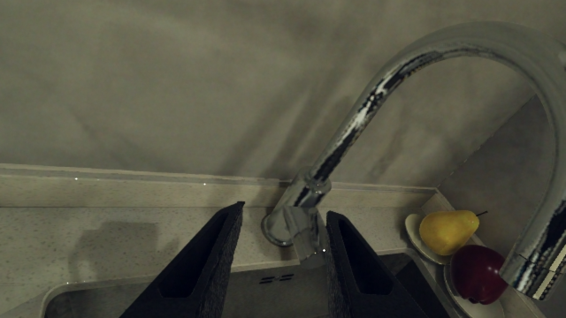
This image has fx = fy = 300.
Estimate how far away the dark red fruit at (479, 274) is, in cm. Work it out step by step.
Real span ≈ 8.1 cm
Edges: (479, 245), (479, 302)
Span in pixels = 302 − 245 = 57 px
Depth = focal length × real span ÷ span in pixels = 300 × 8.1 ÷ 57 = 42.6 cm
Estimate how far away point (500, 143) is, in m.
0.508
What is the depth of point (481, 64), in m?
0.379
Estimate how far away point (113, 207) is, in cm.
33.6
